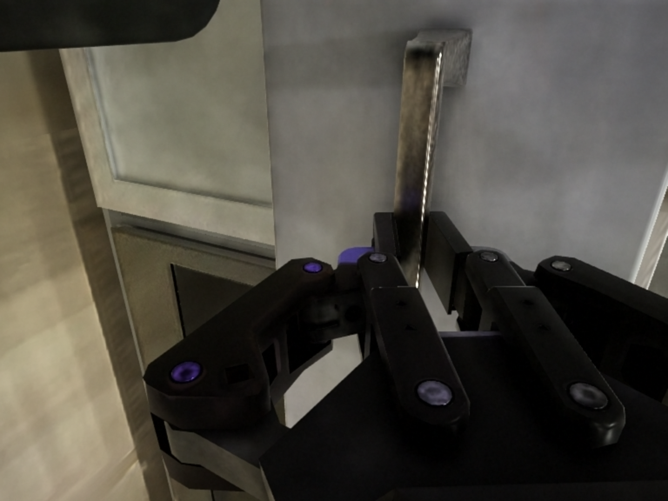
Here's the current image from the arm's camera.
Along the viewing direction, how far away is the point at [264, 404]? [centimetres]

Around 8.7 cm

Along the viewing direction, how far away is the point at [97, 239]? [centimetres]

Around 95.6 cm

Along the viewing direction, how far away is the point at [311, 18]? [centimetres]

Around 17.8 cm

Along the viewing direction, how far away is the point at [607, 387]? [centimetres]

Around 7.8 cm

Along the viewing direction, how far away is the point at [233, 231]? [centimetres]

Around 68.4 cm

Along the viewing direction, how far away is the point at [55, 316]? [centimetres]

Around 90.1 cm

